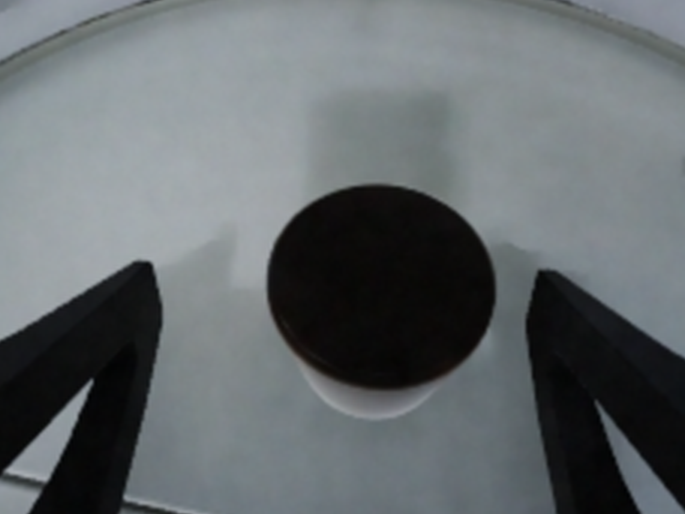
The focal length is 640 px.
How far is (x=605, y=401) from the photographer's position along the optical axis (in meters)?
0.085

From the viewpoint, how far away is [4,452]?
0.233 ft

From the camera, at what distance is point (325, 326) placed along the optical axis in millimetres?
95

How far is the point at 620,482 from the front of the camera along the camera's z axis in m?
0.098

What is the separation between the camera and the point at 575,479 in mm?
98

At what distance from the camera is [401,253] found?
0.330 ft

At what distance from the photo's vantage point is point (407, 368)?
92 mm

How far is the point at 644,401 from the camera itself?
75 mm

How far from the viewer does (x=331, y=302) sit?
0.317 ft
